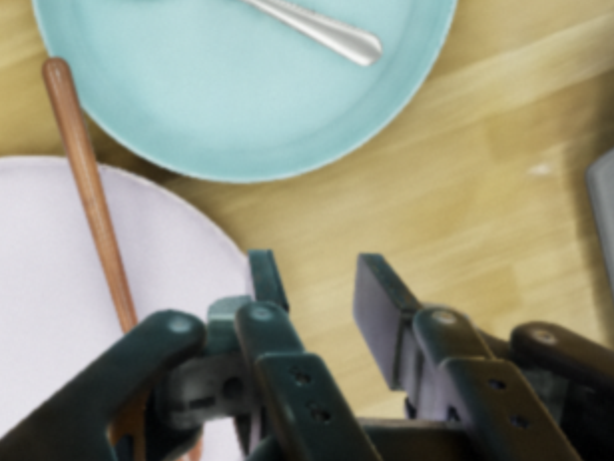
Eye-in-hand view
Prompt: Compare the depth of the brown wooden spoon seen at [84, 156] and the surface at [467, 348]. Which is farther?
Response: The brown wooden spoon seen at [84, 156]

Prompt: For the surface at [300, 382] and the turquoise plate seen at [192, 66], whose distance to the camera is larger?
Response: The turquoise plate seen at [192, 66]

Prompt: What's the camera's distance to the surface at [459, 48]? In centimeters, please.
Response: 27.6 centimeters

Prompt: Which object has the greater depth, the surface at [327, 38] or the surface at [509, 228]?
Response: The surface at [509, 228]

Prompt: Work out how far the surface at [132, 100] is from the camera's viewpoint. In centimeters, please.
Response: 24.4 centimeters

Prompt: From the camera, how far is the surface at [50, 360]? In centimeters, please.
Response: 27.9 centimeters

